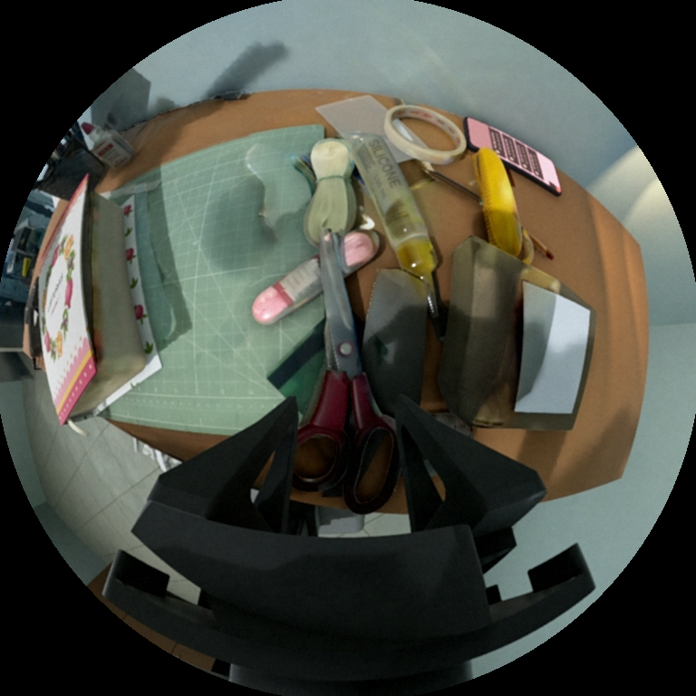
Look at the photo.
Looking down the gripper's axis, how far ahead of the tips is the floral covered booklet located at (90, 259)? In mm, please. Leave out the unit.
55
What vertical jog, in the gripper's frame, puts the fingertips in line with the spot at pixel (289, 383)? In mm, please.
25 down
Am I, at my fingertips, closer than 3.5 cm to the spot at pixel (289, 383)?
nope
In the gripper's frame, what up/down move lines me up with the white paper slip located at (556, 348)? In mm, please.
13 up
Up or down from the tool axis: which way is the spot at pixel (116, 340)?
up
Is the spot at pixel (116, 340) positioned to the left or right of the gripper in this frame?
left
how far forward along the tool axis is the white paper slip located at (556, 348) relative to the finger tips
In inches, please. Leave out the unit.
1.2
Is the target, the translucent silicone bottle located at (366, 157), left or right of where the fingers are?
right
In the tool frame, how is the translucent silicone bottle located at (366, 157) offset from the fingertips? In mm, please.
17 right / 141 up / 118 forward
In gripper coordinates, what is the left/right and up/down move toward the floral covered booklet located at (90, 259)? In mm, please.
227 left / 92 up
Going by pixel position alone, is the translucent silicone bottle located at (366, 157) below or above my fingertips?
above
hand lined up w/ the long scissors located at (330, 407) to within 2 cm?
nope
